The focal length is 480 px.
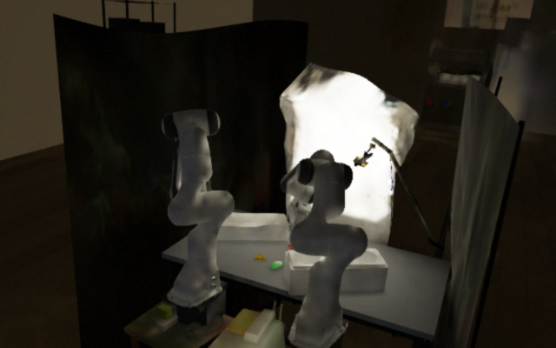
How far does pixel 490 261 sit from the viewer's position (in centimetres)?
151.9

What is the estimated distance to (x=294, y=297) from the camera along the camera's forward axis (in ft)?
6.241

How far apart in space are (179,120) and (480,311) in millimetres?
1267

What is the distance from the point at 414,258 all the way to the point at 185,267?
1071 millimetres

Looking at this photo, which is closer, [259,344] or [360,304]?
[259,344]

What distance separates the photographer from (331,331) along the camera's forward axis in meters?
1.616

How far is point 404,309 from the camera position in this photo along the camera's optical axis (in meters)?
1.836

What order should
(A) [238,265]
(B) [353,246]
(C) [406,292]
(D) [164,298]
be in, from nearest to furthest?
(B) [353,246] < (D) [164,298] < (C) [406,292] < (A) [238,265]

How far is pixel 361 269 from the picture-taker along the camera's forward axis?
6.168 feet

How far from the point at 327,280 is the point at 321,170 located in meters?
0.385

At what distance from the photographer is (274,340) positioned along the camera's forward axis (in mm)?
1314

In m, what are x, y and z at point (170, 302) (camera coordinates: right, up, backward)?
(-0.402, -0.480, -1.786)

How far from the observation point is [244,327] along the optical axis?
1.324 m

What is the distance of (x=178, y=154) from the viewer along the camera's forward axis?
1.981 m

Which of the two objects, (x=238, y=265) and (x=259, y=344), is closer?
(x=259, y=344)

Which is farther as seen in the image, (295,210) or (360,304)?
(295,210)

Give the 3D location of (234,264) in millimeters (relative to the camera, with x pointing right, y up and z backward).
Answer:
(-192, -393, -2084)

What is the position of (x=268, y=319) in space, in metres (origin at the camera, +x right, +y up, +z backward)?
(-0.025, -0.405, -1.326)

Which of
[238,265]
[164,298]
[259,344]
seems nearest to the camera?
[259,344]

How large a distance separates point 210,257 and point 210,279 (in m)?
0.088

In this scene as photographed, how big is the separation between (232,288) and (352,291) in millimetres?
1012

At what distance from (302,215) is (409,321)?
0.698 m

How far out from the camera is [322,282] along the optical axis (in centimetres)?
158.0
